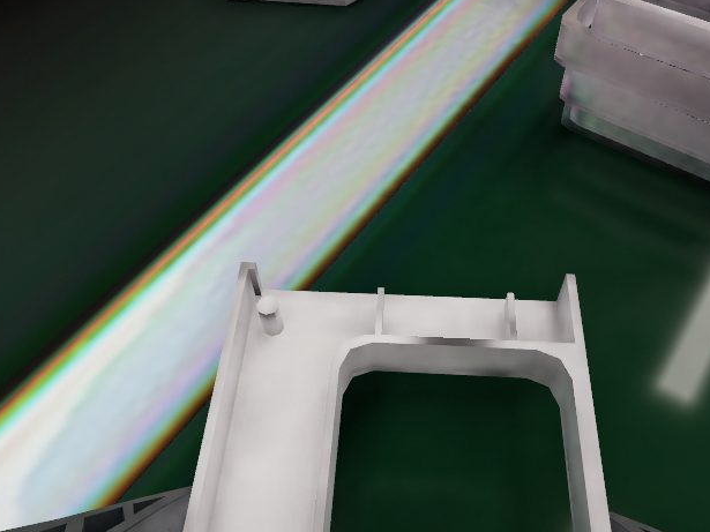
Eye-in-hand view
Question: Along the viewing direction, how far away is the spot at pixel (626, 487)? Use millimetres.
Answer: Its depth is about 143 mm.

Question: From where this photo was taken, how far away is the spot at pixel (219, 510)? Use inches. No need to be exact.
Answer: Its depth is about 5 in.

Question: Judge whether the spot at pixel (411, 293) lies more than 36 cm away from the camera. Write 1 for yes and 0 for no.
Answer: 0

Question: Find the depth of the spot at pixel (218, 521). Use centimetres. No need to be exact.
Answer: Looks like 11 cm.

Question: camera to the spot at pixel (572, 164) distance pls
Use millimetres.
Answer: Roughly 199 mm.

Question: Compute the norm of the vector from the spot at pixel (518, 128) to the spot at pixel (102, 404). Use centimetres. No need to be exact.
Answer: It's about 14 cm.

